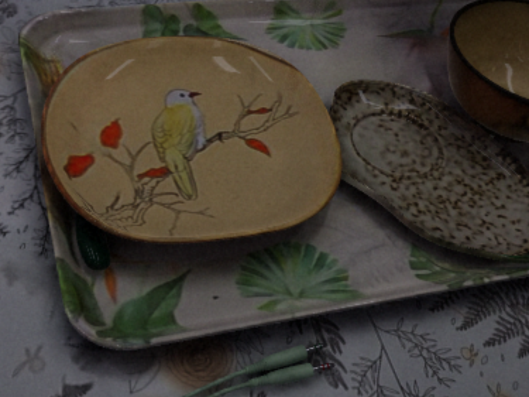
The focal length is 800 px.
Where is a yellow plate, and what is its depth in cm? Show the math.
Location: (256, 151)
Endpoints: (42, 148), (335, 129)
Apparent size = sqrt((335 - 42)^2 + (148 - 129)^2) = 294 px
Real size: about 19.6 cm
Depth = focal length * real size / apparent size = 800 * 19.6 / 294 = 53.3 cm
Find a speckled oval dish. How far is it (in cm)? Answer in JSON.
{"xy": [422, 177], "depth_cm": 55.8}
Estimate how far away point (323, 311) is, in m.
0.460
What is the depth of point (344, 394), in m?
0.449
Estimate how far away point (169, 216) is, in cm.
49.4
